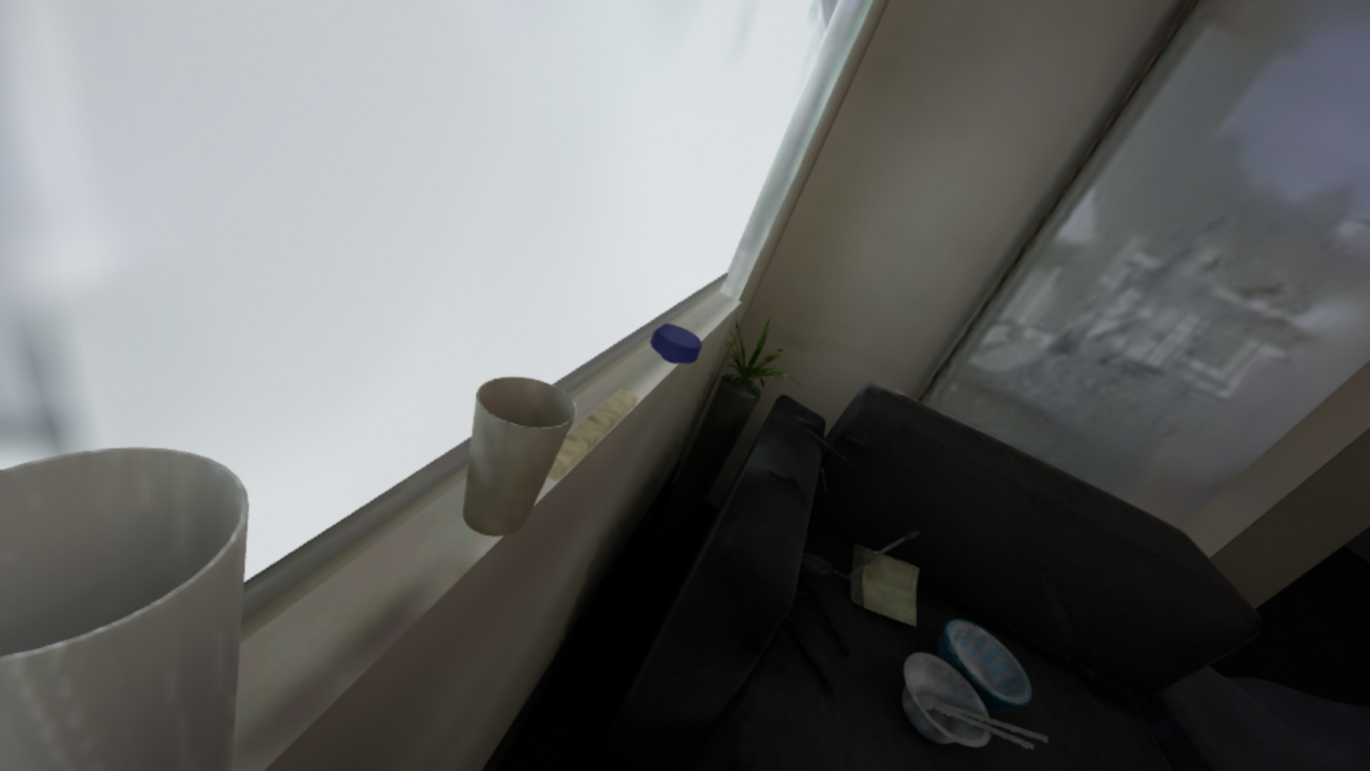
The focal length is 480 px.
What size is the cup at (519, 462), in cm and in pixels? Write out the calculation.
Actual size ≈ 12.2 cm
Edge pixels: (511, 533), (529, 377)
Size in pixels = sqrt((529 - 511)^2 + (533 - 377)^2) = 157 px
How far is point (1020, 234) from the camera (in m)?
1.28
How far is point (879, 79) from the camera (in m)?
1.26
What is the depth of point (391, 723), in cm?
34.9
